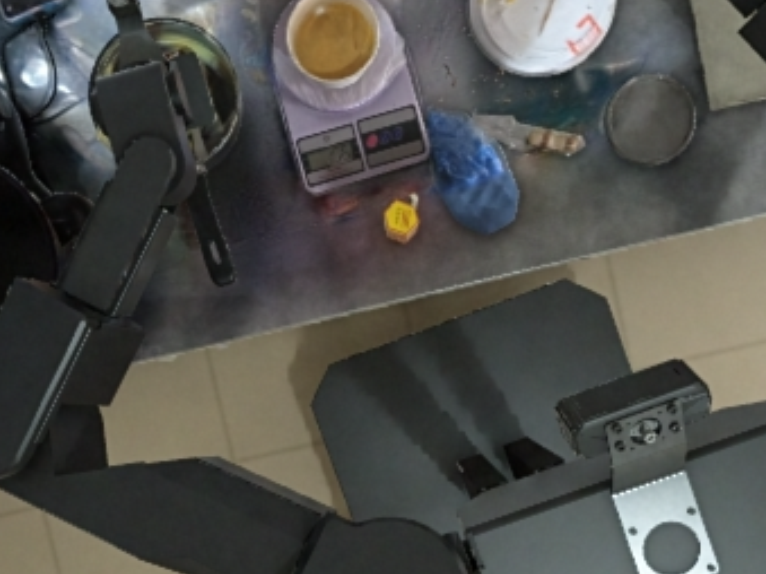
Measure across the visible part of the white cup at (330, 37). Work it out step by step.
Physical span ≈ 10.3 cm
Endpoints: (286, 37), (379, 37)
Apparent span = 379 − 286 = 93 px
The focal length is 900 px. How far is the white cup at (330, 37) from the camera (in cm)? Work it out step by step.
Distance from the camera = focal length × physical span ÷ apparent span = 900 × 10.3 ÷ 93 = 99.7 cm
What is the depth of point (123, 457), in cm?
202.1
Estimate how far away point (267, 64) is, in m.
1.085
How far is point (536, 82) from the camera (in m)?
1.074
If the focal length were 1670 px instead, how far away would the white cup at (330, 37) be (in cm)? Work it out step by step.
Distance from the camera = focal length × physical span ÷ apparent span = 1670 × 10.3 ÷ 93 = 185.0 cm
